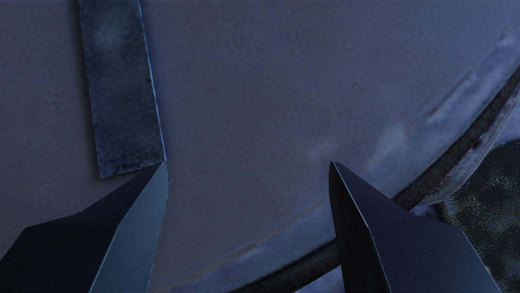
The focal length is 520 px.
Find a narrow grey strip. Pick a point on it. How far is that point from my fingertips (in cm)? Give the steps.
Where the fingertips would meet: pixel (248, 173), depth ~ 10.1 cm
Narrow grey strip: pixel (132, 145), depth ~ 14.9 cm
Ahead = object depth - fingertip depth = 14.9 - 10.1 = 4.8 cm
Right of the fingertips ~ -3.5 cm
Down from the fingertips ~ -0.6 cm
Total distance = sqrt(ahead**2 + right**2 + down**2) = sqrt(4.8**2 + (-3.5)**2 + (-0.6)**2) = 6.0 cm
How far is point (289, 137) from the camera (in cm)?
15.1
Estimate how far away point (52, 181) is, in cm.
15.3
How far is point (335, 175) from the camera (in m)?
0.093
